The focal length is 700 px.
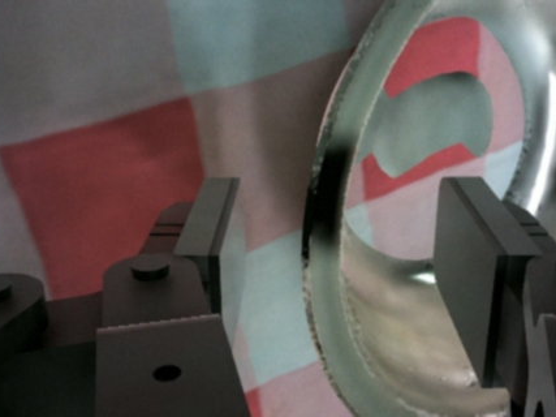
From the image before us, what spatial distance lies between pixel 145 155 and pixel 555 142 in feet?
0.398

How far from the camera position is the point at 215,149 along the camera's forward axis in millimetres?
156

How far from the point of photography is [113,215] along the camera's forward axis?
5.99 inches

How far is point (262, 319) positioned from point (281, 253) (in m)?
0.018

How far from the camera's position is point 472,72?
184mm

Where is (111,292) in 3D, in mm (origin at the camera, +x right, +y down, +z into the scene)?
(-20, 10, 86)

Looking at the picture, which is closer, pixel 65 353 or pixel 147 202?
pixel 65 353

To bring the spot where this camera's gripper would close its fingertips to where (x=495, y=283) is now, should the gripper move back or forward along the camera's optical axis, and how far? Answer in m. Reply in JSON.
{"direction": "back", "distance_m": 0.032}

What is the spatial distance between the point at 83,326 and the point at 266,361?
101 mm

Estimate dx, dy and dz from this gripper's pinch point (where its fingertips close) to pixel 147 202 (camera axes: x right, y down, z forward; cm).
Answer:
(-4.0, -0.6, 2.4)

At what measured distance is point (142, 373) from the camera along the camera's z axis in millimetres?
61

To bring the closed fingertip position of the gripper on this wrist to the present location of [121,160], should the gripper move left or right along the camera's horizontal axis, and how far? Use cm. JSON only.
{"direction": "left", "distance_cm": 4.5}

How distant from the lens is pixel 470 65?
0.183m

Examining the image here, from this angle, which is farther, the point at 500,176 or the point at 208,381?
the point at 500,176

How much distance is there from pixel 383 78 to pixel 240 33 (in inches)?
1.67

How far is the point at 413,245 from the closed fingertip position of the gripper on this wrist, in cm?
6.9

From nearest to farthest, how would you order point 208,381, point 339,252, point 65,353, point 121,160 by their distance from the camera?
point 208,381, point 65,353, point 339,252, point 121,160

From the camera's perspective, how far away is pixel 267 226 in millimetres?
169

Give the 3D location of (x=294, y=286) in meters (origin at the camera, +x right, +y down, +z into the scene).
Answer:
(0.004, 0.020, 0.179)

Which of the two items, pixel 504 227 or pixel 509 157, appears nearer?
pixel 504 227

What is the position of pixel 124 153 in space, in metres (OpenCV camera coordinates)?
(-0.032, -0.012, 0.147)

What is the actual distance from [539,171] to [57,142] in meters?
0.137

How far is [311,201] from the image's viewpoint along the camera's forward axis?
120 mm

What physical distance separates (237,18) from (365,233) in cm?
6.7

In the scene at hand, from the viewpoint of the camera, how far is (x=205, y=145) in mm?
155

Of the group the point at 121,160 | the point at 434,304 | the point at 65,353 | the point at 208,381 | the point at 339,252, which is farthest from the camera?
the point at 434,304

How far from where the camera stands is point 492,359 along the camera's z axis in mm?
103
